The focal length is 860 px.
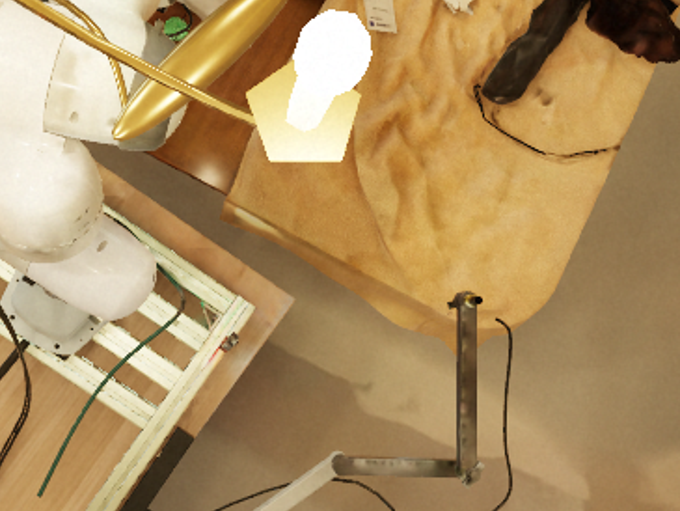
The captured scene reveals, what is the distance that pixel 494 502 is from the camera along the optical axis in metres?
2.211

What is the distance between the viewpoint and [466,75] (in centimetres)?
147.9

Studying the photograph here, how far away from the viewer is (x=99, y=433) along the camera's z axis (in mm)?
1410

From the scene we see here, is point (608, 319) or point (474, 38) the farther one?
point (608, 319)

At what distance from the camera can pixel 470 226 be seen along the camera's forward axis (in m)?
1.463

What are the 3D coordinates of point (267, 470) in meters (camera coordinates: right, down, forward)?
(-0.173, 0.518, 2.130)

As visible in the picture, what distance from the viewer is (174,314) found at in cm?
140.3

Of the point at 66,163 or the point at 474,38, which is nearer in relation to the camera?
the point at 66,163

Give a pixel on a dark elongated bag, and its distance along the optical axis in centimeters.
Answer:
[554,12], 146.0 centimeters

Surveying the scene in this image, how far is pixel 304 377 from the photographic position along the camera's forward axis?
2.159 m

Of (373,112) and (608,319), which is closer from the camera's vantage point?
(373,112)

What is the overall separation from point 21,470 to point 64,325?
0.267 meters

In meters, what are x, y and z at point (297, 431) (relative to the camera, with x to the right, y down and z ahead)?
(-0.102, 0.429, 2.147)

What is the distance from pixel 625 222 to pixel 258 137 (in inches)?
50.92

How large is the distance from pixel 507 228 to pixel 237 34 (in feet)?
3.104

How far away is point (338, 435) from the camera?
2.162m

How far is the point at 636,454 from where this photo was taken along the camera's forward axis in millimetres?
2280

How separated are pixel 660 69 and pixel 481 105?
3.815ft
